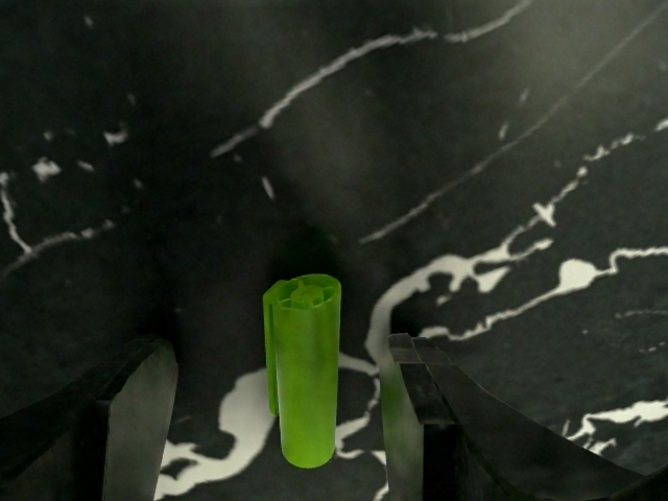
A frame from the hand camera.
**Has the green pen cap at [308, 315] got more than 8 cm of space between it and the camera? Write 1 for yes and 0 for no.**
1

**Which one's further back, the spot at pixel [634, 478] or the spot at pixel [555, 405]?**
Probably the spot at pixel [555, 405].

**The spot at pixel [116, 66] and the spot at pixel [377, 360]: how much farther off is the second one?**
Roughly 3.4 cm.

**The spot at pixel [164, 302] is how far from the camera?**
Its depth is about 14.5 cm.

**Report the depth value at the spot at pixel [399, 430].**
12.1 cm, roughly.

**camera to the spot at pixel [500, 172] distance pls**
I'd say 13.0 cm.

